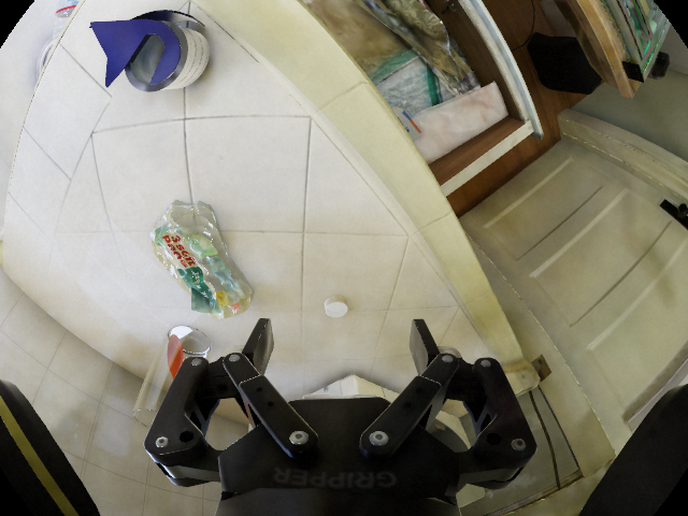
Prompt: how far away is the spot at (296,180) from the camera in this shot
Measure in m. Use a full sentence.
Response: In this image, the depth of the spot at (296,180) is roughly 0.233 m.

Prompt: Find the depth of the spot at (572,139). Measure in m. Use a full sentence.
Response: From the lens, the spot at (572,139) is about 1.031 m away.

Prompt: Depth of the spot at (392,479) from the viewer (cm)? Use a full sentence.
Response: From the lens, the spot at (392,479) is about 6.5 cm away.

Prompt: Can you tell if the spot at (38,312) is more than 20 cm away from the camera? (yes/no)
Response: yes

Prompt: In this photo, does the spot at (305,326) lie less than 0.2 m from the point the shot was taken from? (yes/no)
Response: no

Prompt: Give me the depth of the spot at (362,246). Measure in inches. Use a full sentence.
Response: The spot at (362,246) is at a depth of 11.1 in.

